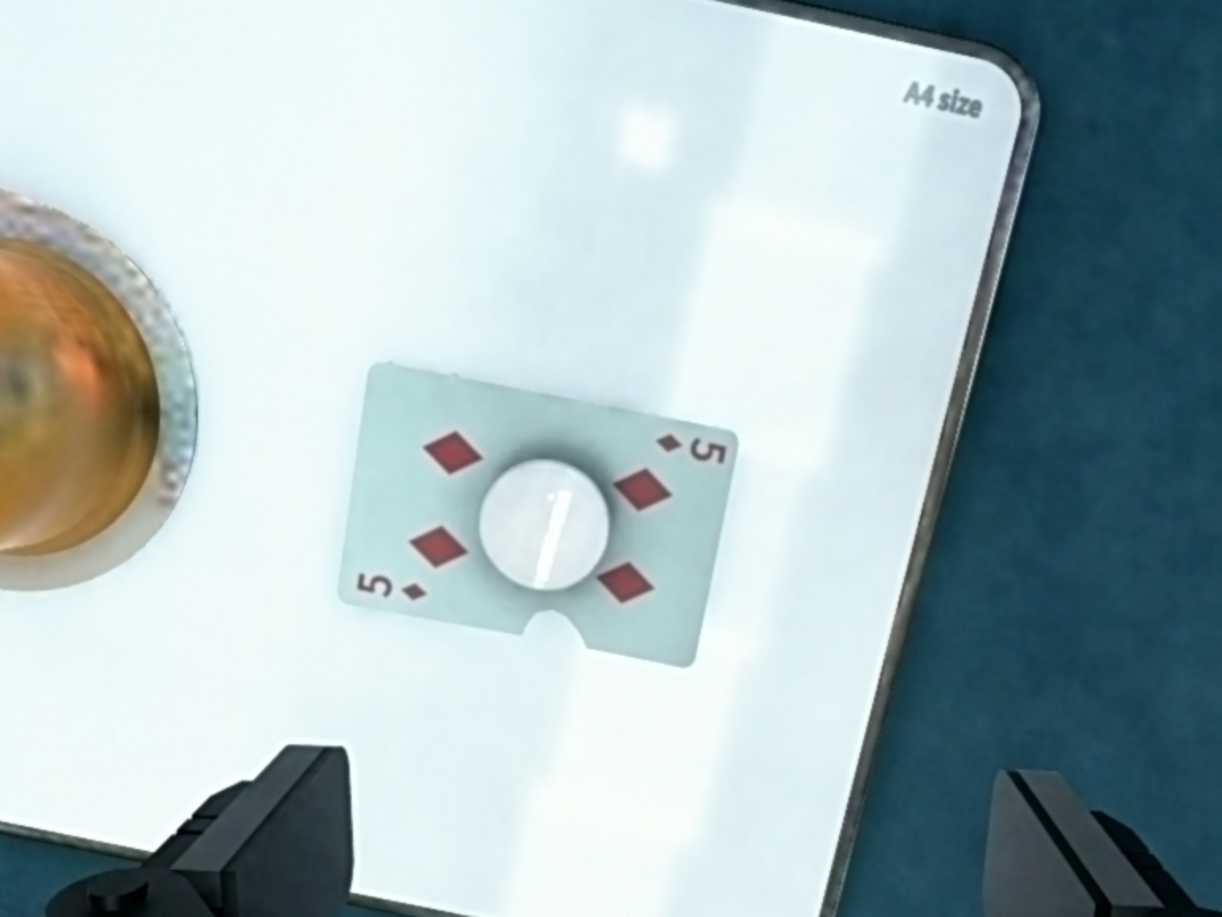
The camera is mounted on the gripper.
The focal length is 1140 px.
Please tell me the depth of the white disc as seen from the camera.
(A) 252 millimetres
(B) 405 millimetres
A
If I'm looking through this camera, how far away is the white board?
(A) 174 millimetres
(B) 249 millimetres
B
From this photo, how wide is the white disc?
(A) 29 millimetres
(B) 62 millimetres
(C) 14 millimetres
A
